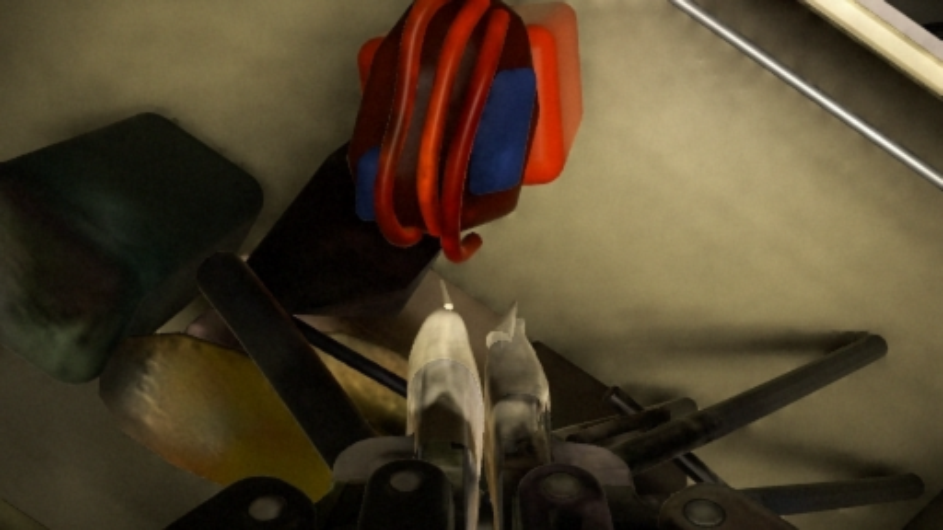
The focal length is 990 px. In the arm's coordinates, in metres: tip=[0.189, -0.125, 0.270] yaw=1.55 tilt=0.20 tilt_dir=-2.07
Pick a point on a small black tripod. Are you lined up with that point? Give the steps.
Small black tripod: pixel (284, 354)
Spot straight below the gripper: (584, 87)
Error right in the picture: about -0.074 m
Error up in the picture: about -0.051 m
Picture right, in the arm's axes = (cos(yaw), sin(yaw)) = (cos(1.55), sin(1.55)) = (0.021, 1.000)
Picture up, in the arm's axes = (-sin(yaw), cos(yaw)) = (-1.000, 0.021)
Move = error right * picture right + error up * picture up = -0.074 * (0.021, 1.000) + (-0.051) * (-1.000, 0.021) = (0.049, -0.075) m
New position = tip + move = (0.189, -0.125) + (0.049, -0.075) = (0.238, -0.200) m
Distance to move = sqrt(0.049^2 + (-0.075)^2) = 0.090 m
Lined up (within 0.02 m)? 0.090 >= 0.02, so no
